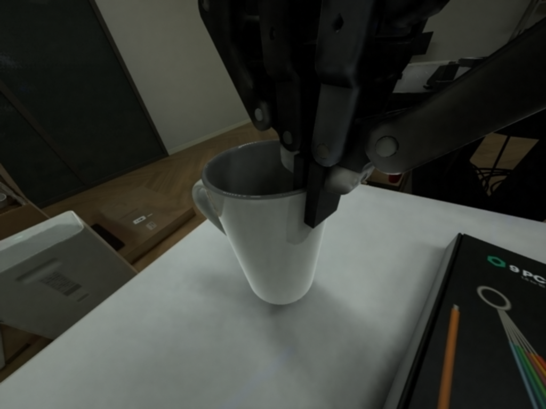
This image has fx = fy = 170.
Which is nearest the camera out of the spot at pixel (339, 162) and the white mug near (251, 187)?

The spot at pixel (339, 162) is nearer the lens.

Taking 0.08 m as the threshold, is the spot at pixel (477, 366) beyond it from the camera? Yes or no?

Yes

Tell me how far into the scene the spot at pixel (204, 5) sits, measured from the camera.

Its depth is about 0.069 m.

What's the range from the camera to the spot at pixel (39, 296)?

I'd estimate 0.635 m.

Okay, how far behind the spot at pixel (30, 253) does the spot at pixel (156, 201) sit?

Roughly 0.905 m farther from the camera.

